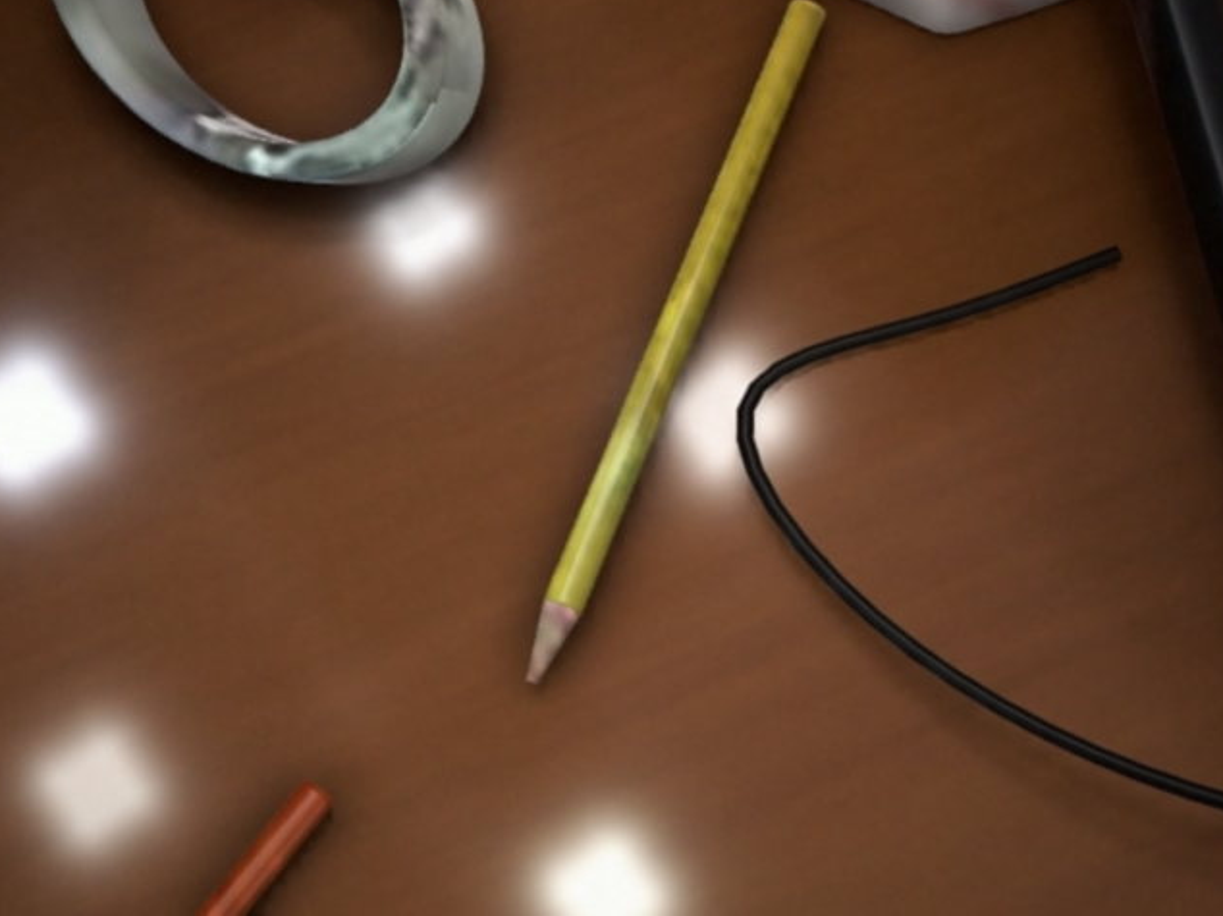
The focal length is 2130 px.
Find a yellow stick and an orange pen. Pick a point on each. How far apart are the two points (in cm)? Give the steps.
Yellow stick: at (759, 114), depth ≈ 42.5 cm
Orange pen: at (305, 810), depth ≈ 38.1 cm
Gap across the image ≈ 15.6 cm
Depth gap = 42.5 - 38.1 = 4.4 cm
Distance = sqrt(gap across the image^2 + depth gap^2) = sqrt(15.6^2 + 4.4^2) = 16.2 cm
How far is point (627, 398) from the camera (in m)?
0.408
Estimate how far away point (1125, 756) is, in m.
0.371
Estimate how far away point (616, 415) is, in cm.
41.2
